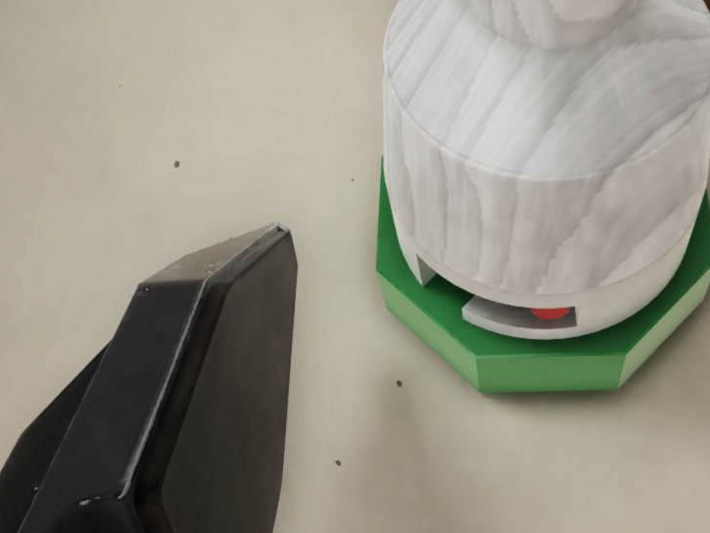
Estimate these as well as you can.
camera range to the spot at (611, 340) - 10.8 centimetres
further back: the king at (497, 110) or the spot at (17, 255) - The spot at (17, 255)
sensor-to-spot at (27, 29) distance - 17.1 centimetres
